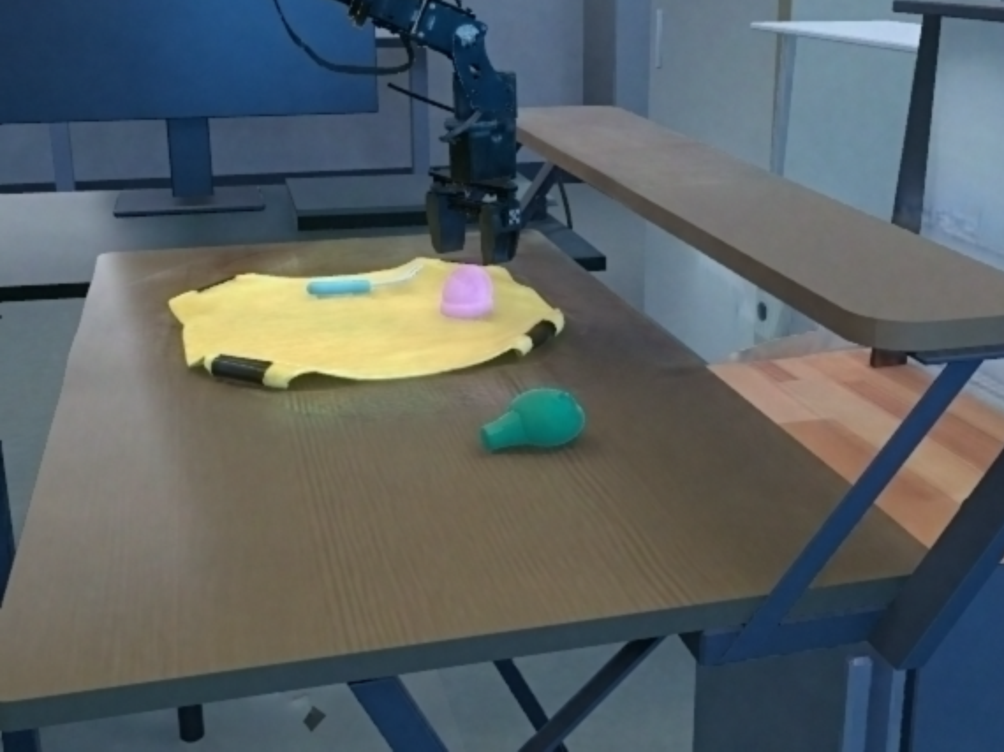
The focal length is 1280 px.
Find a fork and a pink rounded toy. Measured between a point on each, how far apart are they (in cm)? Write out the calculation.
Fork: pixel (310, 289), depth ≈ 107.9 cm
Pink rounded toy: pixel (471, 282), depth ≈ 101.6 cm
Difference across the image ≈ 14.0 cm
Depth difference = 107.9 − 101.6 = 6.3 cm
Total distance = √(difference across the image² + depth difference²) = √(14.0² + 6.3²) = 15.4 cm
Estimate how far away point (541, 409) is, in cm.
75.4
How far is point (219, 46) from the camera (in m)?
1.848
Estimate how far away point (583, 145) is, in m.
1.075
